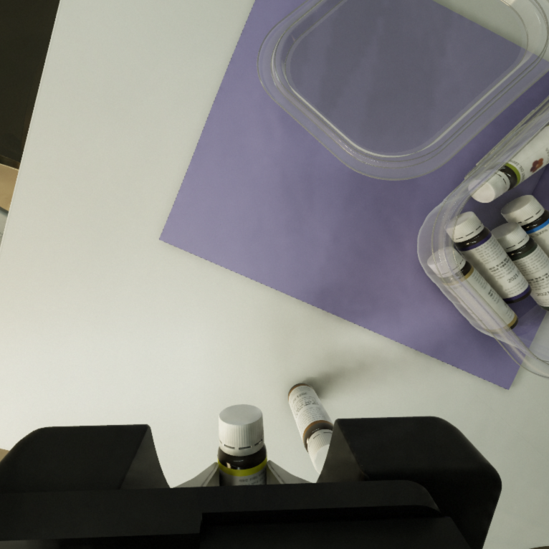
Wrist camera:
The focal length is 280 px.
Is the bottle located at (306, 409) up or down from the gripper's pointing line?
You'd move down.

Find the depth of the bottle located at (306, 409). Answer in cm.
Depth: 20.2 centimetres.

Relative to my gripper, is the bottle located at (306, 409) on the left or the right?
I'd say right.

